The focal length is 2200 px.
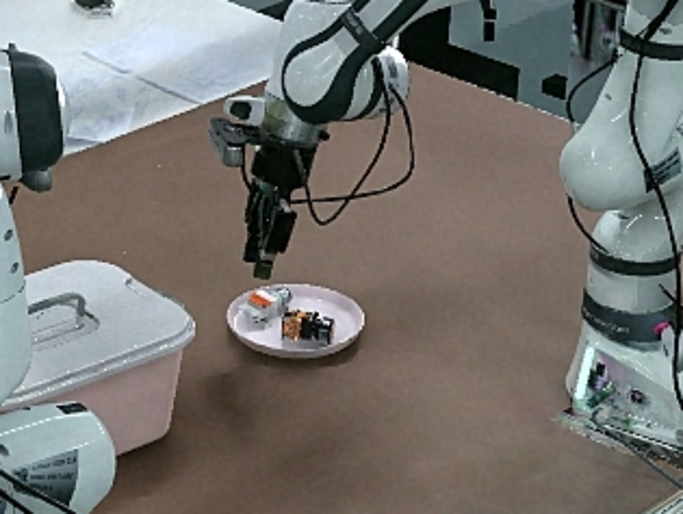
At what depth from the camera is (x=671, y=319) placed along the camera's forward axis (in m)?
2.73

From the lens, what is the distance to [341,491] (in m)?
2.62

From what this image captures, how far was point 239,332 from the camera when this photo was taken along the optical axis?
2941 mm

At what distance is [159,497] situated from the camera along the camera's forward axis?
259.1 centimetres

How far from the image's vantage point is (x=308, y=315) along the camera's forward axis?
292.6cm

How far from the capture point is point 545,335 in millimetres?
2990

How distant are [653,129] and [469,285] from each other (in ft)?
1.92

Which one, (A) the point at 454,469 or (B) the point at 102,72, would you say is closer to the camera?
(A) the point at 454,469

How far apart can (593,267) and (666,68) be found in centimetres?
29.7

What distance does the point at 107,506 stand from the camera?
256.9cm

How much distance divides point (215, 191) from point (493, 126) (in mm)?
526

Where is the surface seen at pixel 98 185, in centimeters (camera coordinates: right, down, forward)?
(-36.7, -10.8, 333.6)

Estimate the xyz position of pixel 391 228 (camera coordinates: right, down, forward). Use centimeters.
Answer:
(7.4, -4.1, 325.5)

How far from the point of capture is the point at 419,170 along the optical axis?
11.292ft

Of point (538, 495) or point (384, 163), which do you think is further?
point (384, 163)

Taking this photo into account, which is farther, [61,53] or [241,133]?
[61,53]

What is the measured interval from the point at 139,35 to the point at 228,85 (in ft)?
0.87

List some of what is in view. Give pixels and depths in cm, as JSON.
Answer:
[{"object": "black orange switch", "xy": [306, 324], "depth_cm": 291.3}]
